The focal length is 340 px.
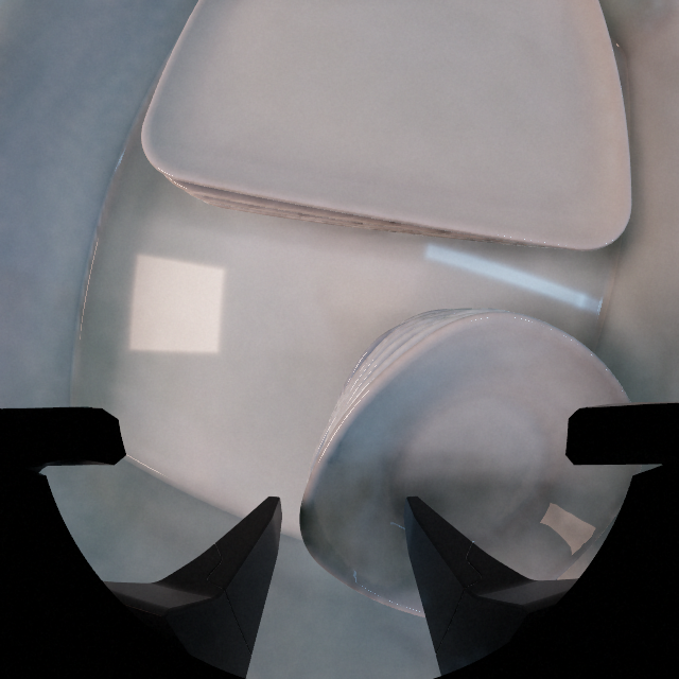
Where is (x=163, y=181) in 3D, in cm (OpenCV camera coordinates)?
(-11.4, -10.3, 18.3)

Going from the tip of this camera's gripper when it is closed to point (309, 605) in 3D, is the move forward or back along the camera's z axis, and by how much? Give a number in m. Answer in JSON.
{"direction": "forward", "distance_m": 0.037}

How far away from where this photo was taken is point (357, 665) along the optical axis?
0.11 metres

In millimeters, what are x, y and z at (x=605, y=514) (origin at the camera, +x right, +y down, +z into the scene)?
(113, 74, 98)

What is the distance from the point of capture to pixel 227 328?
0.19m

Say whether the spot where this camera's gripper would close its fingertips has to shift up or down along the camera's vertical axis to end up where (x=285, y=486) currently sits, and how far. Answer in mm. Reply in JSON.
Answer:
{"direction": "down", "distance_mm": 32}

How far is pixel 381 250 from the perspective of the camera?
0.18 metres

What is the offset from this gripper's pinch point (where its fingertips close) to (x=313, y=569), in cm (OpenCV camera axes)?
(-1.7, 8.1, 6.4)

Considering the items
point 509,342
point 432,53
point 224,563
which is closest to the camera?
point 224,563

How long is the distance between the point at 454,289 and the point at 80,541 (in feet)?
0.84

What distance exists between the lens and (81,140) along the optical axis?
0.14 m

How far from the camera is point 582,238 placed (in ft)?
0.36

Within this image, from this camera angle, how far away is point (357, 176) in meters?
0.13

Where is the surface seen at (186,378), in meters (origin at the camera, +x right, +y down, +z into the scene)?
(-0.096, 0.024, 0.196)

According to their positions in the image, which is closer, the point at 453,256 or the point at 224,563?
the point at 224,563

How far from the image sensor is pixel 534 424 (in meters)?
0.12

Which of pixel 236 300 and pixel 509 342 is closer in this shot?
pixel 509 342

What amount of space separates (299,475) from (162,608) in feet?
0.54

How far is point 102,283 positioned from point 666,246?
348 millimetres

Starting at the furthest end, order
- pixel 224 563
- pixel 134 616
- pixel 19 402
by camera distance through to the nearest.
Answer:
1. pixel 19 402
2. pixel 224 563
3. pixel 134 616

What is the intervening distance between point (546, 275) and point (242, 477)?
0.22 meters

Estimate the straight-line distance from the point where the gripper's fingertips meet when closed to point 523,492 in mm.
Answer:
83

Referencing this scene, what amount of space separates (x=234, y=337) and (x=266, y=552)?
12.8 cm

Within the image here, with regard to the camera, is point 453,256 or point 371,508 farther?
point 453,256

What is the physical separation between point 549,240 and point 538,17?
0.504 ft

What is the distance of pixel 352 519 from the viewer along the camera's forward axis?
0.12 m

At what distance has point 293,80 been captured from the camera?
12.8cm
